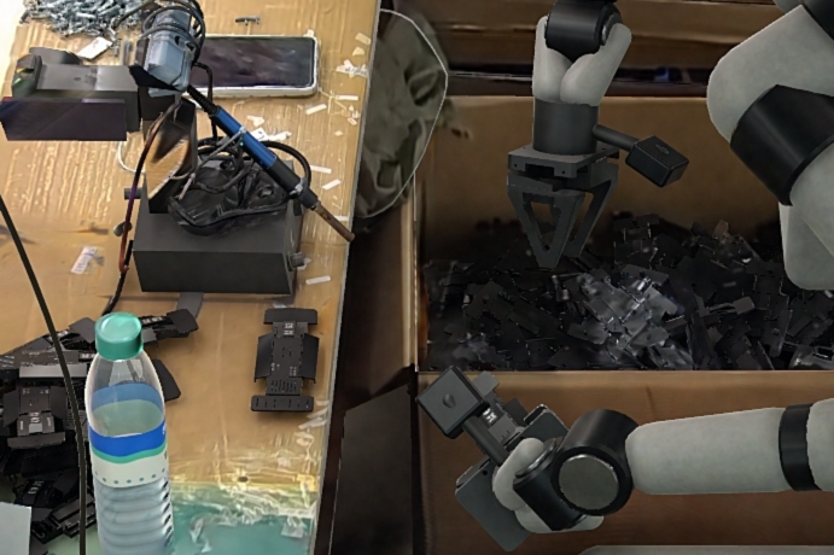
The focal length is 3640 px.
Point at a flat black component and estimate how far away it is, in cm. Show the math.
Position in the image: (290, 356)
Edge pixels: (255, 357), (317, 363)
Span in the image = sqrt((317 - 255)^2 + (363 - 357)^2) = 62 px
Real span: about 5.0 cm
Distance from the camera = focal length * real span / span in the image = 3640 * 5.0 / 62 = 293.5 cm
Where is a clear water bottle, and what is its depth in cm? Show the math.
Position in the image: (139, 478)
Edge pixels: (91, 461), (167, 455)
Span in the image = sqrt((167 - 91)^2 + (461 - 455)^2) = 76 px
Real span: about 5.6 cm
Distance from the camera = focal length * real span / span in the image = 3640 * 5.6 / 76 = 268.2 cm
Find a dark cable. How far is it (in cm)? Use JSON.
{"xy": [257, 209], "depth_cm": 297.6}
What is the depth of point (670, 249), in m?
3.825
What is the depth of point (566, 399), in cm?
351.5
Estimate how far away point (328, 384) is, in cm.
291.5
